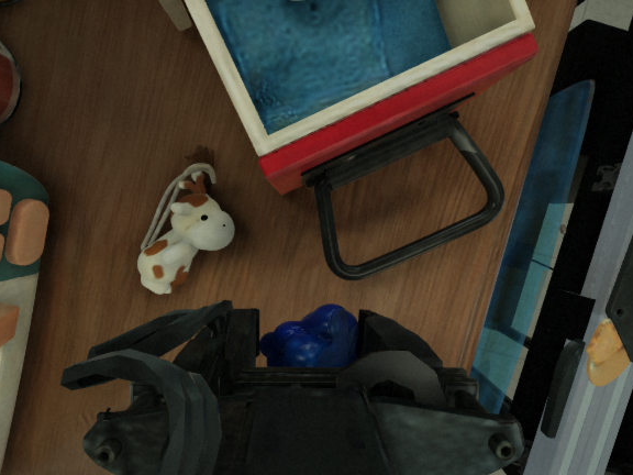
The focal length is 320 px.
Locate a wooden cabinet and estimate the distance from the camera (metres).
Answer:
(180, 21), 0.181 metres

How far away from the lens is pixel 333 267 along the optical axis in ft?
0.537

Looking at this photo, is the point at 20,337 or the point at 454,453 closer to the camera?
the point at 454,453

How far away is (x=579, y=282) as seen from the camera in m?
0.248

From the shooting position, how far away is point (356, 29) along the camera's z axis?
14.6cm

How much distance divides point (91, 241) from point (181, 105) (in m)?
0.102

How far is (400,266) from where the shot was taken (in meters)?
0.208

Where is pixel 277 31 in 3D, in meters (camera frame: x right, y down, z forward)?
(-0.018, -0.093, 0.142)

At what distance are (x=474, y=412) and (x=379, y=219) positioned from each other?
0.140 metres

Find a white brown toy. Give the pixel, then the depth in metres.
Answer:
(162, 269), 0.178 metres

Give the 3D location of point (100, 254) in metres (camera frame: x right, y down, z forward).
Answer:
(-0.136, 0.011, 0.199)

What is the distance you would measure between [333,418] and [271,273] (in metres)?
0.144

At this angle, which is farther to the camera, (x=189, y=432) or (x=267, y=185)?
(x=267, y=185)

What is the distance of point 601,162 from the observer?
0.794ft

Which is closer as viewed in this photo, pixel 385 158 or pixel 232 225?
pixel 385 158

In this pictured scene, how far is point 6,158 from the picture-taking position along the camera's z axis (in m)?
0.192

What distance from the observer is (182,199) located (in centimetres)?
17.6

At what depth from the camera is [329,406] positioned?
0.223 feet

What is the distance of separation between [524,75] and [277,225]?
0.605 ft
